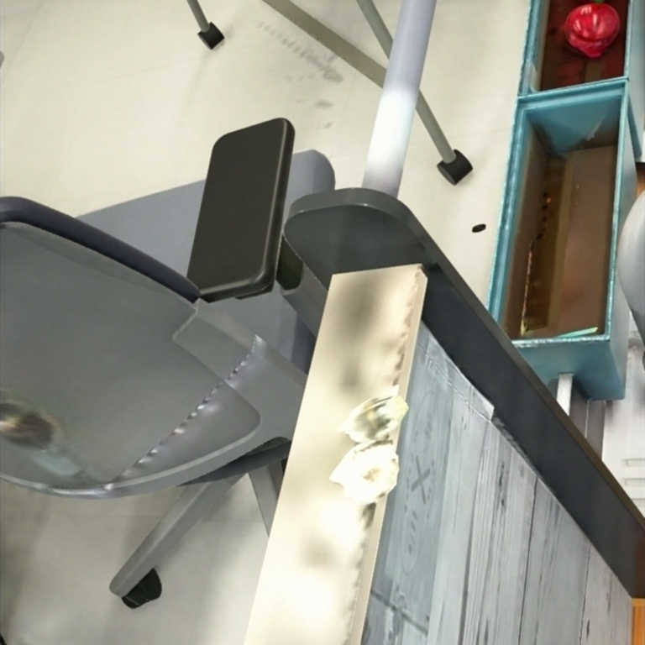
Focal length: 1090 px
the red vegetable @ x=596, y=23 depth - 38.6 inches
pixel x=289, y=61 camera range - 97.7 inches
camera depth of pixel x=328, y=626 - 16.7 inches
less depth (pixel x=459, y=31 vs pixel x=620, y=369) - pixel x=620, y=369
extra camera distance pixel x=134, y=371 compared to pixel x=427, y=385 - 23.7 inches
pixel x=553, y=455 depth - 26.1 inches
